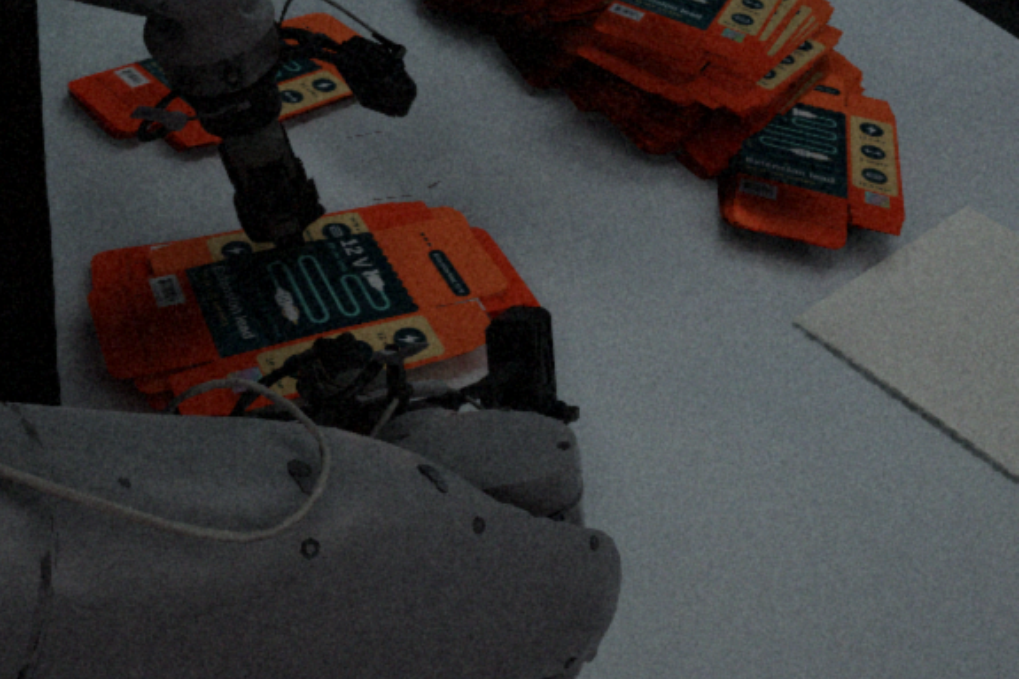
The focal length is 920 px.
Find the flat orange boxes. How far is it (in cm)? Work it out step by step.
Pixel: (796, 188)
Opposite edges: (721, 172), (898, 155)
Apparent size = √((898 − 721)² + (172 − 155)²) = 178 px
Actual size ≈ 17.8 cm
Depth = focal length × actual size / apparent size = 920 × 17.8 / 178 = 92.0 cm
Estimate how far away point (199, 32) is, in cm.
52.4
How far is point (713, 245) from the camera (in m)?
0.814
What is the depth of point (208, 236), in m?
0.727
